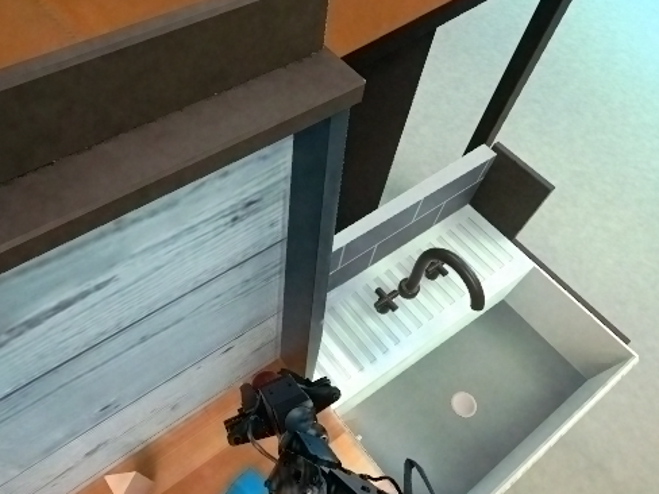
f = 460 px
Is the light wooden block near column 130, row 490 nearer the camera than pixel column 89, row 115 is? Write 1 for yes and 0 for no.
0
Checking: how far is pixel column 621, row 91 from my camera right now? Report lengths in metres.
1.82 metres from the camera.
pixel column 349, row 35 further from lens than pixel column 596, row 146
Write 1 for yes and 0 for no.
0
